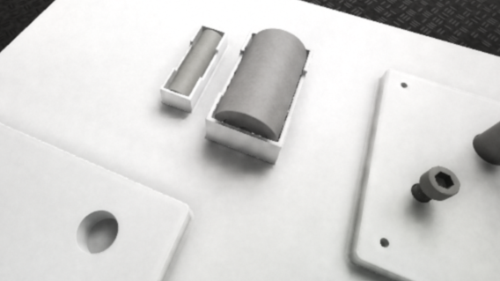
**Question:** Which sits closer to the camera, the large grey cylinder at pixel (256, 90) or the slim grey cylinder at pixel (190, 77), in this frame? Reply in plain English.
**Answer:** The large grey cylinder is closest.

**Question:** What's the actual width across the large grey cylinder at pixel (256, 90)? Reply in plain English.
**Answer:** About 0.031 metres.

